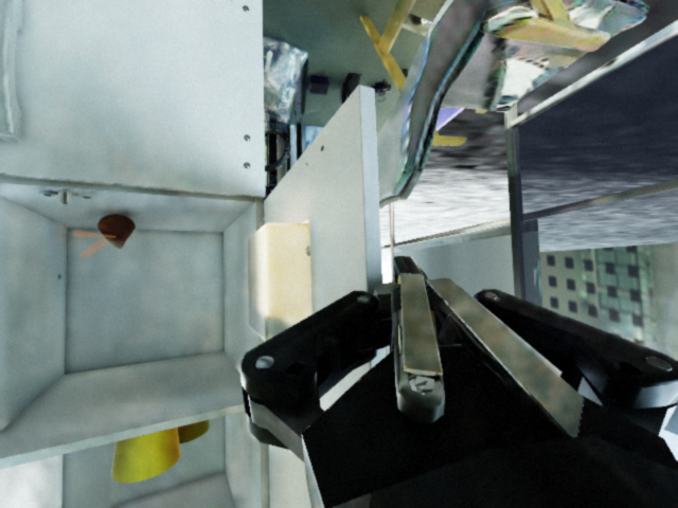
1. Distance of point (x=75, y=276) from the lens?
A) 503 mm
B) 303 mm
A)
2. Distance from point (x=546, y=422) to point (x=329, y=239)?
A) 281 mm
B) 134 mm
B)
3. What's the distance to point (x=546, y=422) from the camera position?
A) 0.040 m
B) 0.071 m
B)
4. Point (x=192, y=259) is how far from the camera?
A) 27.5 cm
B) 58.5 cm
B)
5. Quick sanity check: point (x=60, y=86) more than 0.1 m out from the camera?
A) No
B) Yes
B)
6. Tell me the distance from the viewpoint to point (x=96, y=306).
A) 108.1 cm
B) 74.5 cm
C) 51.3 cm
C)
